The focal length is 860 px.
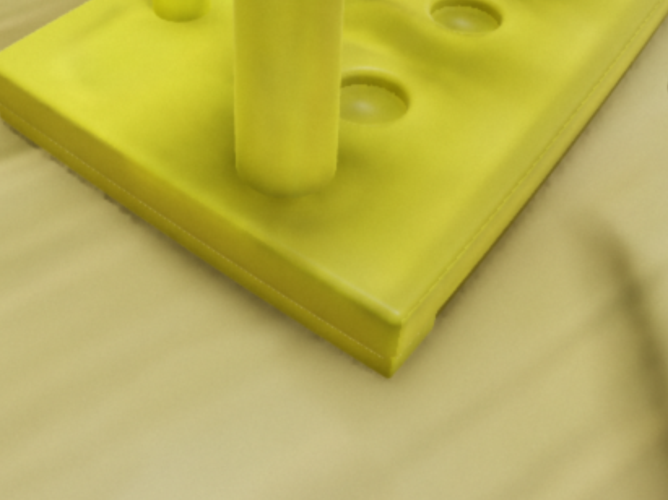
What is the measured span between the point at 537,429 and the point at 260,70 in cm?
5.7

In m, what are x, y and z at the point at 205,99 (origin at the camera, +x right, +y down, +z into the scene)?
(-0.019, -0.023, 0.127)

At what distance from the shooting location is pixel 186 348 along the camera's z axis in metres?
0.113

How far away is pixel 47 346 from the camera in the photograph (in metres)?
0.112

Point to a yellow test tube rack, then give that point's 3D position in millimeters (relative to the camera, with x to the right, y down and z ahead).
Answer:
(338, 177), at (1, -10, 117)

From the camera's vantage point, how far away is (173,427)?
105mm

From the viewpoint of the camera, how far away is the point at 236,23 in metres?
0.098

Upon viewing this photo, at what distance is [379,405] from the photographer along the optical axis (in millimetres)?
109

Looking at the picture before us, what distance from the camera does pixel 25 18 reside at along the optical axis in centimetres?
16.4

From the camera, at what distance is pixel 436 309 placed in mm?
112

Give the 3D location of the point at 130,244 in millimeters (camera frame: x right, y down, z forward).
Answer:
(-30, 0, 125)

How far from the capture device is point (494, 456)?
104 mm
